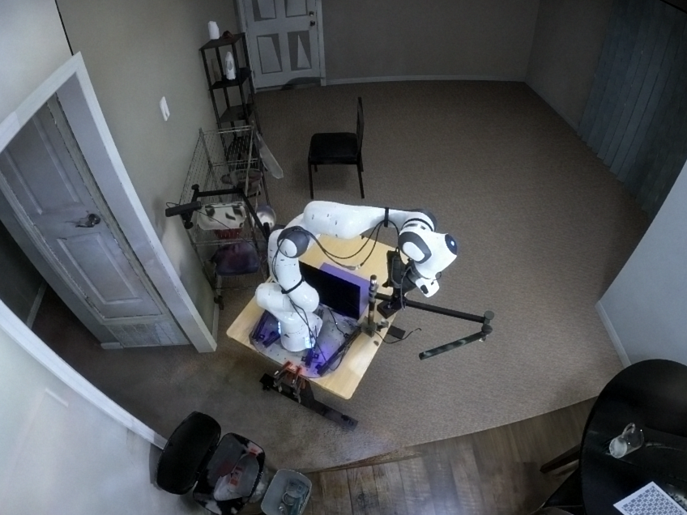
Q1. the small grey open wastebasket at (279, 488) further than 2.9 m from cam
Yes or no?
A1. No

Q2. What distance is the table at (683, 448) from the camera at, in m?
A2. 1.27 m

Q3. what is distance of the black bin at (191, 440) to the camera
In m, please.
A3. 1.53 m

Q4. Estimate the camera's range to the glass mug at (636, 436). In m, please.
A4. 1.28 m

Q5. I'd like to know which is nearer the camera: the spot at (462, 302) or the door at (56, 214).
A5. The door at (56, 214)

Q6. Which lies at the greater depth: the spot at (179, 180) or the spot at (367, 222)?
A6. The spot at (179, 180)

Q7. At what distance from the camera does the spot at (302, 257) appear, in m?
A7. 2.16 m

Q8. Estimate the distance that separates the door at (56, 214) and the small grey open wastebasket at (279, 488). In m, please.
A8. 1.87 m

